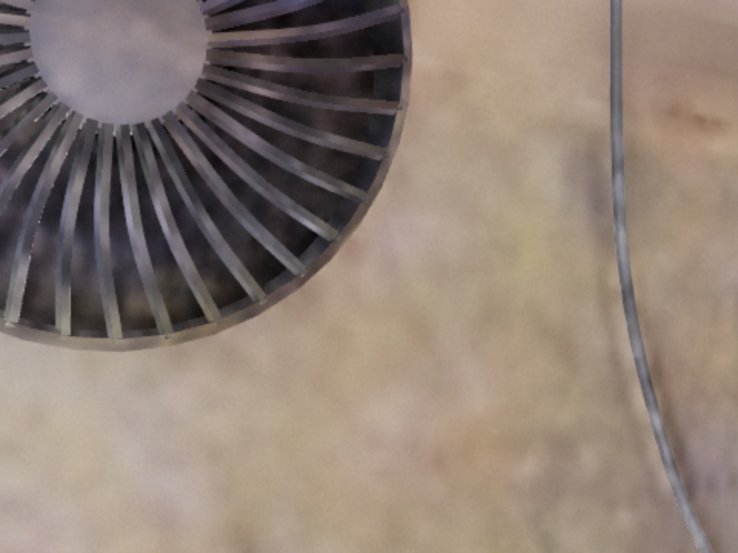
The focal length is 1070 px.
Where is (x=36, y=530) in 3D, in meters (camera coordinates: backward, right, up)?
(-0.407, -0.128, -0.098)

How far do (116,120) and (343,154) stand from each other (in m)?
0.090

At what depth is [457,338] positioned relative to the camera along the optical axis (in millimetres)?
465

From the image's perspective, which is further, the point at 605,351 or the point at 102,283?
the point at 605,351

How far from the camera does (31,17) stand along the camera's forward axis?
336 mm

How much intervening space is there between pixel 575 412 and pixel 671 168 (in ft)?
0.409

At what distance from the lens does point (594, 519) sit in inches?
18.83

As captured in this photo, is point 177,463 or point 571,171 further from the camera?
point 571,171

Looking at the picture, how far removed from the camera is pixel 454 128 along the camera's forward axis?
0.472 metres

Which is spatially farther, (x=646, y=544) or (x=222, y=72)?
(x=646, y=544)

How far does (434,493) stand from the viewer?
45.7cm

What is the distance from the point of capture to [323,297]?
0.448 m

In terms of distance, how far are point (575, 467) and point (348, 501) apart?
10.6 centimetres

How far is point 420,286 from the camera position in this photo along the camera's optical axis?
1.515ft

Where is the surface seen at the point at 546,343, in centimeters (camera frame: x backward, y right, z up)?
(-47.8, 7.9, -3.0)

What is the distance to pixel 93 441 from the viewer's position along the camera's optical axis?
416 mm

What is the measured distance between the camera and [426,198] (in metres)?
0.466

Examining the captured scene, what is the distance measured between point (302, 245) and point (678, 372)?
0.207 metres

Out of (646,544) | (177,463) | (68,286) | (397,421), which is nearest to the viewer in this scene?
(68,286)

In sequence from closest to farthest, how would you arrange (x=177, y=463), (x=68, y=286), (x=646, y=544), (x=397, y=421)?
(x=68, y=286)
(x=177, y=463)
(x=397, y=421)
(x=646, y=544)

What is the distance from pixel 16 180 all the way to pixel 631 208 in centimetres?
28.2

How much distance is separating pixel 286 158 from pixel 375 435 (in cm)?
14.3

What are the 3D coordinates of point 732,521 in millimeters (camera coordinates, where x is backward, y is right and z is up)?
(-500, 169, -114)
